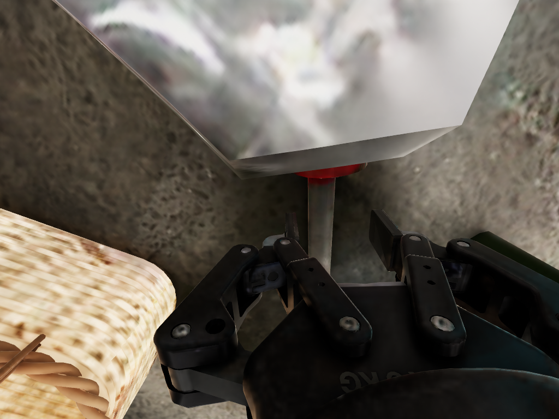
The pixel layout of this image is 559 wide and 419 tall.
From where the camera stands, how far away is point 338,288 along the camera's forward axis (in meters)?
0.087

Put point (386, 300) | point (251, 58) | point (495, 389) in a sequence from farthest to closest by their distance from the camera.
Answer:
point (386, 300)
point (251, 58)
point (495, 389)

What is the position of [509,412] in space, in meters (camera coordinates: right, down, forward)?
(0.029, 0.026, 0.034)

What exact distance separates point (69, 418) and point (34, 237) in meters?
0.164

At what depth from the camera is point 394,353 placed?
72mm

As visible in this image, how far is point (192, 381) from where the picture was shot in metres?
0.078

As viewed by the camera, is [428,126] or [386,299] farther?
[386,299]

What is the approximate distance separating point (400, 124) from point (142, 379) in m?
0.299

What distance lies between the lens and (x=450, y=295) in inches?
3.23

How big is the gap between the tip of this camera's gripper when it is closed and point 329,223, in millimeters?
39

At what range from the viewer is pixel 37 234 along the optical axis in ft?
0.720

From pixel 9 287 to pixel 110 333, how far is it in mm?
71

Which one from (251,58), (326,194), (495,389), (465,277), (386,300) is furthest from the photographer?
(326,194)

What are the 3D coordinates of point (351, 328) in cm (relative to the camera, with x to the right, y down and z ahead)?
(1.9, 3.2, 7.1)

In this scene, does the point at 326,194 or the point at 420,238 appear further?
the point at 326,194

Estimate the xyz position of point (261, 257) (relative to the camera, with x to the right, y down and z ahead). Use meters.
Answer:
(-0.008, 0.023, 0.124)

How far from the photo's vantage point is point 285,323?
83 millimetres

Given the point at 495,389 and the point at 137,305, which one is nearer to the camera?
the point at 495,389

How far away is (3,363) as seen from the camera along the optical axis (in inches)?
5.39

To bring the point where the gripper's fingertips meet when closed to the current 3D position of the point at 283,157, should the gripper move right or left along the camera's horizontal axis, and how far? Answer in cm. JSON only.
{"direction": "left", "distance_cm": 3.3}

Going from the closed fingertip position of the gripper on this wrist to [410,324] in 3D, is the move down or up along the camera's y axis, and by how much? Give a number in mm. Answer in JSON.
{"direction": "down", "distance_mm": 26}

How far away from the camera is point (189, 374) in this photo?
0.077m

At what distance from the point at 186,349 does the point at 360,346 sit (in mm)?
47

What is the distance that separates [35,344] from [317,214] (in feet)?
0.619

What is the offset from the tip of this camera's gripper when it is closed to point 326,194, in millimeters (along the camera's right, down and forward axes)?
(1, -21, 26)

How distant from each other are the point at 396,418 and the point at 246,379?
0.044 m

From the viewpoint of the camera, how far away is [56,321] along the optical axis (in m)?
0.166
